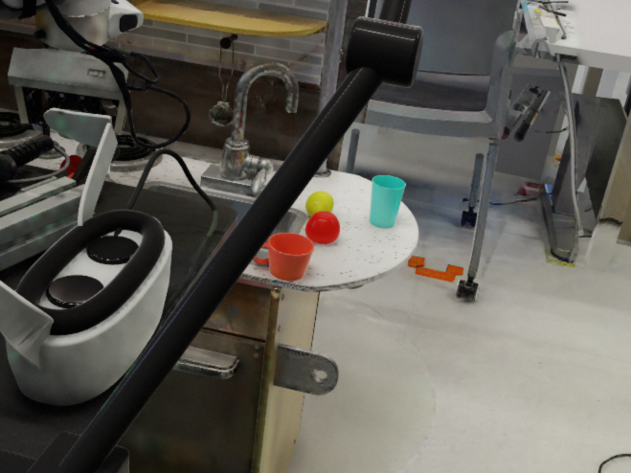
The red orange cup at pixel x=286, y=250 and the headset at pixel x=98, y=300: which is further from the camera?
The red orange cup
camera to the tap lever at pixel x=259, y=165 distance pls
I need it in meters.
Approximately 1.23 meters
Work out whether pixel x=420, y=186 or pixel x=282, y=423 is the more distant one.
Pixel x=420, y=186
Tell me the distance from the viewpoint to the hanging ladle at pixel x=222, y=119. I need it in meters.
Approximately 1.31 meters
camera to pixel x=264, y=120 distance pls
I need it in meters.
Approximately 1.36 meters
